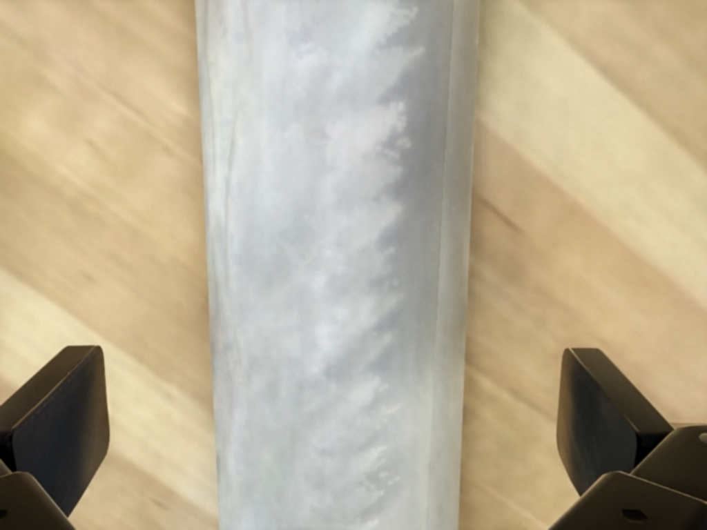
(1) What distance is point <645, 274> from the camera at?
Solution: 19.4 centimeters
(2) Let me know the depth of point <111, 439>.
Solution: 20.6 centimeters
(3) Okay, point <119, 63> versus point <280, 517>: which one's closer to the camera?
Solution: point <280, 517>
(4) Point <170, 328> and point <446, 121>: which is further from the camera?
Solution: point <170, 328>
